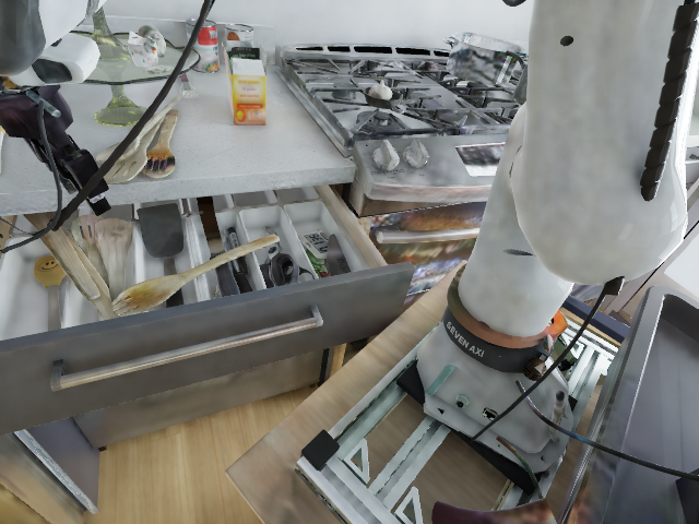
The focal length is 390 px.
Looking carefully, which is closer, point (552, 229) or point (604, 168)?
point (604, 168)

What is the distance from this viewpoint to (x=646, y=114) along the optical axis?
25.0 cm

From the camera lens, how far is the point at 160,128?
30.63 inches

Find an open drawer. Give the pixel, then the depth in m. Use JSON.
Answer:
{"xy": [44, 362], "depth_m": 0.459}

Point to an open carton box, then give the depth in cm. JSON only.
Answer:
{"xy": [243, 93], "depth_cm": 79.3}

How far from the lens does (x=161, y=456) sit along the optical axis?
1150 millimetres

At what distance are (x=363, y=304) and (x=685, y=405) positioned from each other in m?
0.418

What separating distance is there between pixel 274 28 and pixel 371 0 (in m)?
0.322

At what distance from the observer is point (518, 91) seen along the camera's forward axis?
41.85 inches

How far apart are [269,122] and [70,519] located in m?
1.026

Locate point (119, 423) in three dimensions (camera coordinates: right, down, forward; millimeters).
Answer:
(-623, 436, 1046)

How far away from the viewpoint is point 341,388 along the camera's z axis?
22.86 inches

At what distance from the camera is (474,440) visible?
0.493m

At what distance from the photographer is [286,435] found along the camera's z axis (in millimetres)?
518

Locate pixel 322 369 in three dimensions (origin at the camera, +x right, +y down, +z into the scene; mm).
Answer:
(-90, 360, 1293)

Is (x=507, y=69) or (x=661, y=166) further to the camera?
(x=507, y=69)

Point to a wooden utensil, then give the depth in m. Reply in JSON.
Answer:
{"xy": [147, 289], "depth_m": 0.598}

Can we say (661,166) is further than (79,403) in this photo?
No

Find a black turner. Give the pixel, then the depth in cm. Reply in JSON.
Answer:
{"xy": [167, 227], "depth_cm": 72.6}

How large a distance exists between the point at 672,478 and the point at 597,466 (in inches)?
4.03

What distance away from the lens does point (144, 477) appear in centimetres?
110.4
